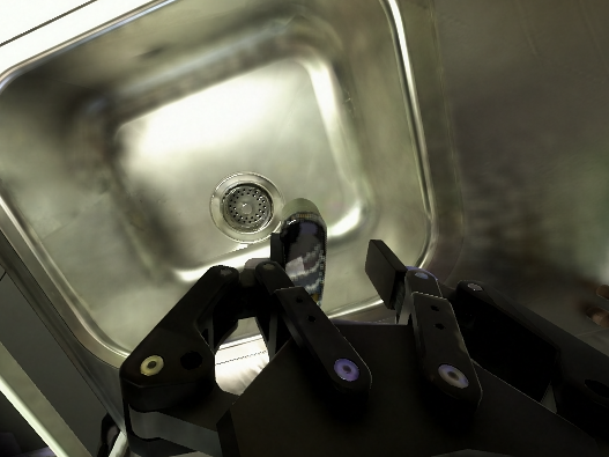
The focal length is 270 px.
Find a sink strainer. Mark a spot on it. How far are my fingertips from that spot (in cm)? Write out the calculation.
Where the fingertips would meet: at (323, 249), depth ≈ 16.7 cm
Sink strainer: at (246, 205), depth ≈ 45.0 cm
Forward = object depth - fingertip depth = 45.0 - 16.7 = 28.3 cm
Right of the fingertips ≈ -6.5 cm
Down from the fingertips ≈ -3.2 cm
Distance = √(forward² + right² + down²) = √(28.3² + (-6.5)² + (-3.2)²) = 29.2 cm
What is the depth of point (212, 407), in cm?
6.8
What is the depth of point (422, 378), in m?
0.07
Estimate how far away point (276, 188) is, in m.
0.43
